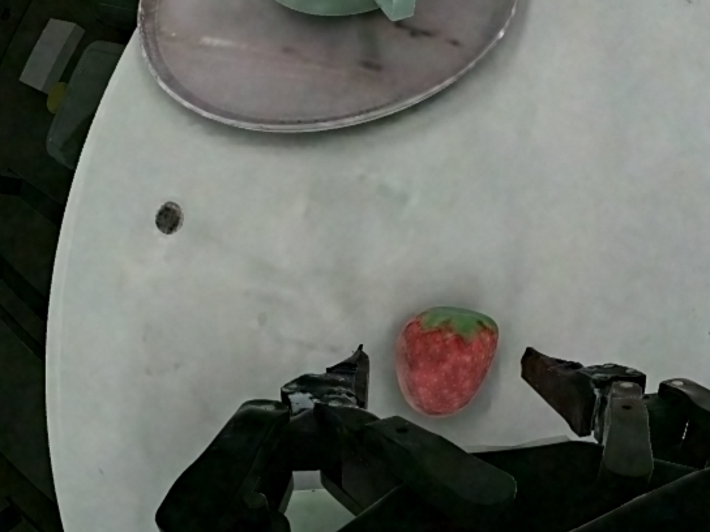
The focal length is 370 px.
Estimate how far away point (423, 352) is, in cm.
16.0
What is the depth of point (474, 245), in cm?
20.3
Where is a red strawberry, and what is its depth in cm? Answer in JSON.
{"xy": [440, 346], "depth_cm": 15.7}
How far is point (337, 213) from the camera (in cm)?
20.1
